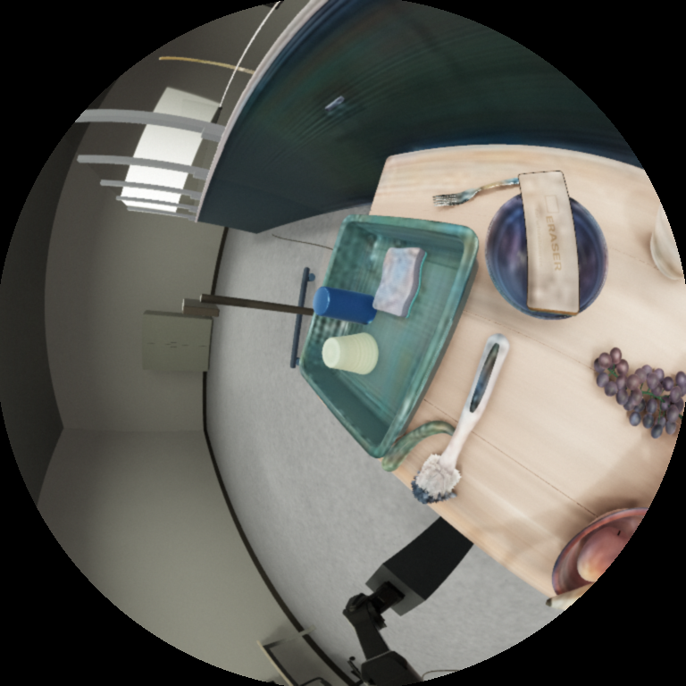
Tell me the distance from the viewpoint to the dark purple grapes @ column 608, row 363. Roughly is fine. 0.13 meters
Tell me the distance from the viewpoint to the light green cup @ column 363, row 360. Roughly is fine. 0.41 meters
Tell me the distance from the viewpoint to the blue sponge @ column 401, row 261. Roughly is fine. 0.36 meters
